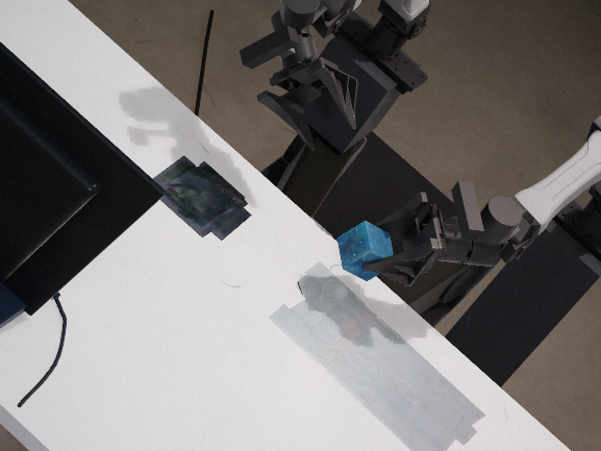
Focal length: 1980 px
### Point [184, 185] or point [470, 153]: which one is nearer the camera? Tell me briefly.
point [184, 185]

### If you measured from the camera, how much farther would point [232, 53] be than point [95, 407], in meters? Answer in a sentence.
The gap is 2.10 m.

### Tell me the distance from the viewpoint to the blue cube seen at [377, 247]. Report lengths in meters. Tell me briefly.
Roughly 2.98 m from the viewpoint.

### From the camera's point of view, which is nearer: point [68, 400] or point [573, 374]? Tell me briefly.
point [68, 400]

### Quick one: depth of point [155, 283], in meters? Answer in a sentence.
The camera is 2.88 m from point [155, 283].

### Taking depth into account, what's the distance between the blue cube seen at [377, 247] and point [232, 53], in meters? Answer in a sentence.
It comes to 1.84 m.

